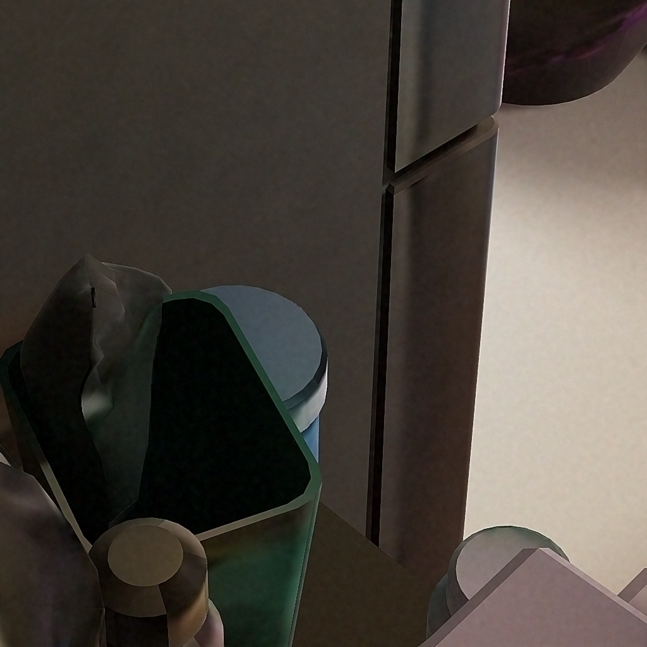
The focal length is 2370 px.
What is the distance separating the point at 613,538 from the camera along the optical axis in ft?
7.272

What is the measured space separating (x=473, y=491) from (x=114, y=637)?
161.3cm

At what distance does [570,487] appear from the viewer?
7.401 ft

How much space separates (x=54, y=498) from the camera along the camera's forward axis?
685 mm

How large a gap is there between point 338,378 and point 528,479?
1.243 meters

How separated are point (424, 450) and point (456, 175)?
0.181 meters

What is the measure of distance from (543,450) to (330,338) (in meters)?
1.294

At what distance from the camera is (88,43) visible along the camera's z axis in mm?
788

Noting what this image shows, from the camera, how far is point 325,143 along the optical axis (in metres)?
0.923

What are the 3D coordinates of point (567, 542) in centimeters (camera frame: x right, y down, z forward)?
(22.7, 20.4, 221.3)

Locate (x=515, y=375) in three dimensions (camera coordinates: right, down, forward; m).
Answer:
(0.190, 0.052, 2.348)

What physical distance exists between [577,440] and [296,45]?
146.2 cm

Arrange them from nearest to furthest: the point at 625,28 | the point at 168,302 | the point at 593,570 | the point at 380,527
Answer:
the point at 168,302, the point at 380,527, the point at 593,570, the point at 625,28

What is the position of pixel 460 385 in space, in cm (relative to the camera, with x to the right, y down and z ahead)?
(6.5, 3.0, 112.6)

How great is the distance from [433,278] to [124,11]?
0.966ft

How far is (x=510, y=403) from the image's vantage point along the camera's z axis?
232.4cm

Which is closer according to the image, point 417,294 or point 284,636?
point 284,636

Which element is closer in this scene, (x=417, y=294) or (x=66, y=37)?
(x=66, y=37)

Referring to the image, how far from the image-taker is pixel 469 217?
40.85 inches

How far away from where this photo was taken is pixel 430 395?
3.645ft

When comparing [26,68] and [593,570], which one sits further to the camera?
[593,570]

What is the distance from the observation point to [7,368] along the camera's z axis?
28.00 inches

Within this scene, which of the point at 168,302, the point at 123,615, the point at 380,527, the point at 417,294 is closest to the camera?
the point at 123,615
